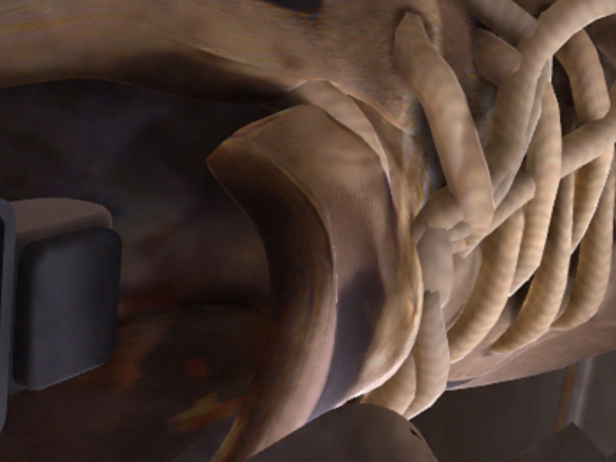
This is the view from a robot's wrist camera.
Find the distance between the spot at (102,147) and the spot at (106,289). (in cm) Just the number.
8.5
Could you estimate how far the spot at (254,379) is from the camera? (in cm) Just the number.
15.3
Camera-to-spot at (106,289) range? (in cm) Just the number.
16.1
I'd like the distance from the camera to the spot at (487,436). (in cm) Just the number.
49.1
